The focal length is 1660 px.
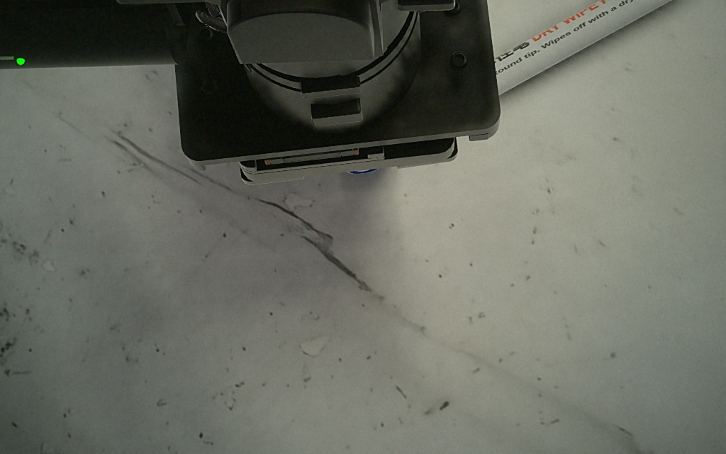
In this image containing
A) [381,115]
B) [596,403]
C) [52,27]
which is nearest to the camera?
[52,27]

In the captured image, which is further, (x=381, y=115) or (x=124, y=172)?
(x=124, y=172)

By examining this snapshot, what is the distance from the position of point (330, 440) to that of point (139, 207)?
0.379 feet

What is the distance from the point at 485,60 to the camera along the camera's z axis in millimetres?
529

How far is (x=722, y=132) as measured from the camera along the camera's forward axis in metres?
0.628

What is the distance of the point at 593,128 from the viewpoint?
2.071 ft

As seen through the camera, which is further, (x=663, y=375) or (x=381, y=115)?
(x=663, y=375)

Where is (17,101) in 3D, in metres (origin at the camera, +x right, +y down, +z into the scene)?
(-0.135, -0.049, 0.648)

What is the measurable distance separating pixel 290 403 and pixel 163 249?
0.077 metres

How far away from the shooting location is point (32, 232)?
2.089ft

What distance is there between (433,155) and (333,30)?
17.8 cm

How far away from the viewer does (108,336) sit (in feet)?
2.057

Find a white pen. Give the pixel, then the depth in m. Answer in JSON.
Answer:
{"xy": [575, 33], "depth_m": 0.626}

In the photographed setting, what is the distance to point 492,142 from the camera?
632mm

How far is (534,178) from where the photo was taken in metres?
0.629

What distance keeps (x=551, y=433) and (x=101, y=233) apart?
0.186m

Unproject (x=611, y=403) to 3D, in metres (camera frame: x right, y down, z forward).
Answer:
(0.091, 0.065, 0.610)

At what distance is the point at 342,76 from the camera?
475 mm
